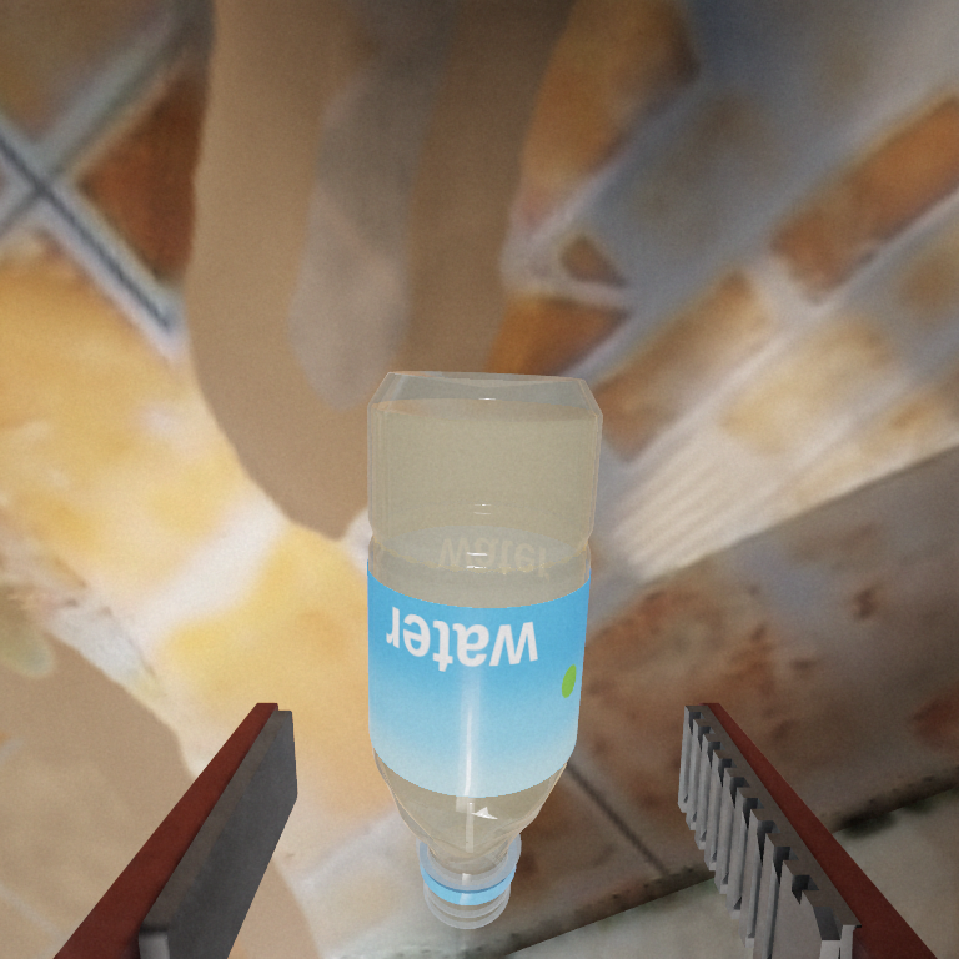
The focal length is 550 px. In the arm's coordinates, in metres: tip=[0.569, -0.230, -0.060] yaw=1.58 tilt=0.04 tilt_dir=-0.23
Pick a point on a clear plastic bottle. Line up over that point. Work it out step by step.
Clear plastic bottle: at (467, 781)
Going straight down, the gripper lands at: (487, 682)
Gap right in the image ~ -0.004 m
Gap up in the image ~ -0.026 m
Image right, in the arm's axes = (cos(yaw), sin(yaw)) = (cos(1.58), sin(1.58)) = (-0.009, 1.000)
Image up, in the arm's axes = (-sin(yaw), cos(yaw)) = (-1.000, -0.009)
Move = gap right * image right + gap up * image up = -0.004 * (-0.009, 1.000) + (-0.026) * (-1.000, -0.009) = (0.026, -0.004) m
Goal = tip + move = (0.569, -0.230) + (0.026, -0.004) = (0.595, -0.234) m
Distance to move = sqrt(0.026**2 + (-0.004)**2) = 0.026 m
Lined up already (within 0.02 m)? 0.026 >= 0.02, so no
